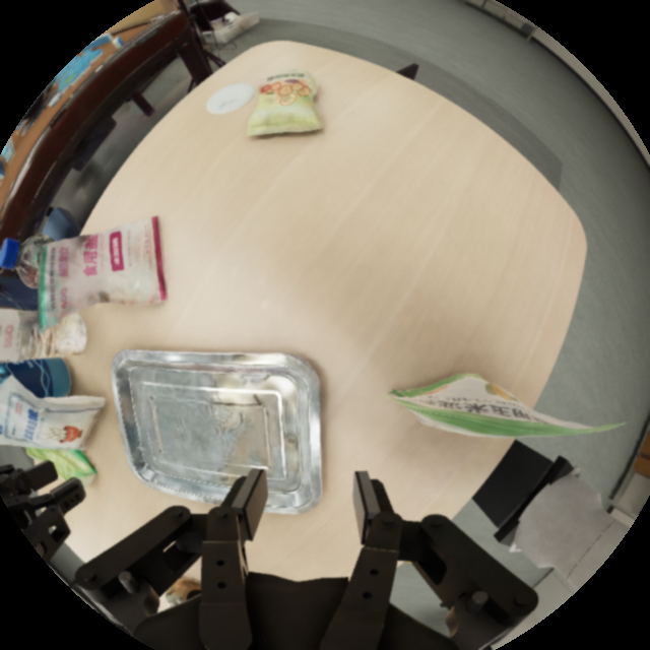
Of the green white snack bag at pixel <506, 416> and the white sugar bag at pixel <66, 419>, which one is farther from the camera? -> The white sugar bag, it's more distant.
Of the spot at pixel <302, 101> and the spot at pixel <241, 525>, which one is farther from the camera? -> The spot at pixel <302, 101>, it's more distant.
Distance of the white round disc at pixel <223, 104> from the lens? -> About 24.4 cm from the camera.
